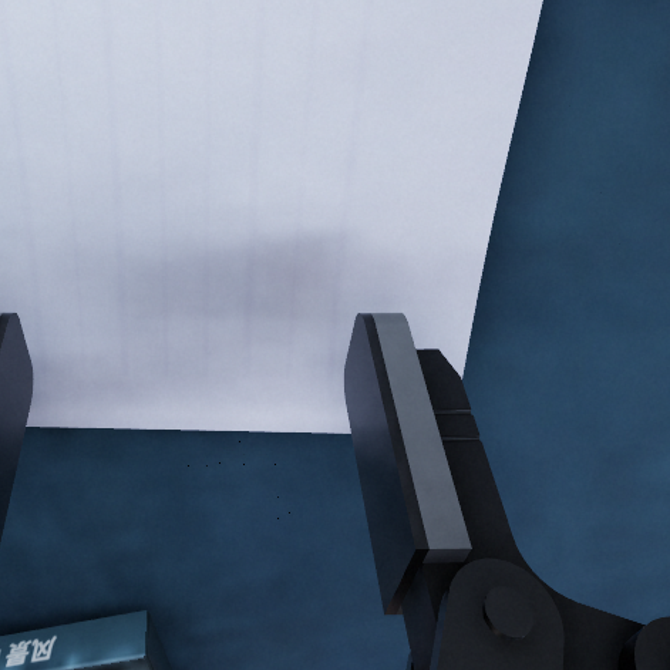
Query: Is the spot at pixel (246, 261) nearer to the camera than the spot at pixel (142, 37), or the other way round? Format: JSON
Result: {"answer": "spot at pixel (142, 37)"}
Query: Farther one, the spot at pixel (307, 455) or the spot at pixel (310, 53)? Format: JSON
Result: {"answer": "spot at pixel (307, 455)"}
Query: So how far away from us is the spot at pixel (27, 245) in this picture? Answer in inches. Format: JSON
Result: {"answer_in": 4.8}
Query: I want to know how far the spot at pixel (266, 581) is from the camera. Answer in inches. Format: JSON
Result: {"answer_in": 7.3}
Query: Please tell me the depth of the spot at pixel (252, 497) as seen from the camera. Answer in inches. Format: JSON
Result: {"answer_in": 6.7}
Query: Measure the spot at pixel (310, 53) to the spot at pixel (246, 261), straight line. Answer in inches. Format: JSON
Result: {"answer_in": 1.6}
